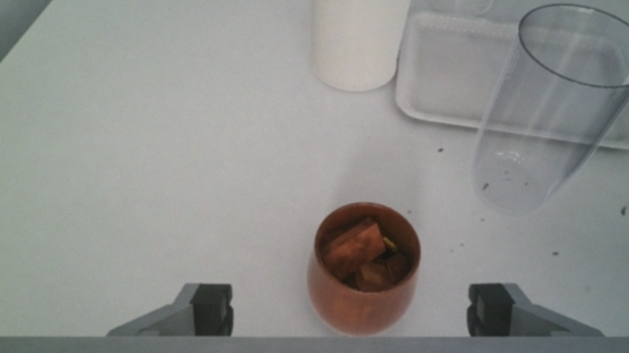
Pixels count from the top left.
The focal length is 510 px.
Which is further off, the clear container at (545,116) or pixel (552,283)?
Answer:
Pixel (552,283).
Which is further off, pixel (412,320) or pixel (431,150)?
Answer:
Pixel (431,150).
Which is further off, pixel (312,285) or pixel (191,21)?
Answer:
Pixel (191,21).
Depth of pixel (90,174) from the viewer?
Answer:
44.1 cm.
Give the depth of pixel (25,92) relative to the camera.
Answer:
50.0 cm.
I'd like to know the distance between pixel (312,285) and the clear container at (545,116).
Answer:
18.6 cm.
